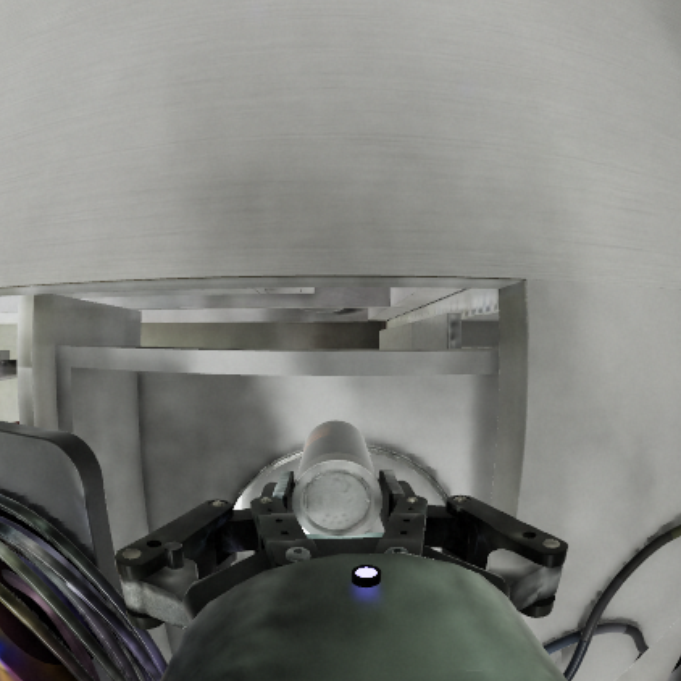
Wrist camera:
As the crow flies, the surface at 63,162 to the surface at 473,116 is 0.248 m.
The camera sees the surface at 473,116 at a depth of 0.195 m.
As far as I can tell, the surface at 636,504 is 0.197 m from the camera.
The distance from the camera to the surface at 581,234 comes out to 0.196 m.
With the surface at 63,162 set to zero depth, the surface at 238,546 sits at -0.051 m.
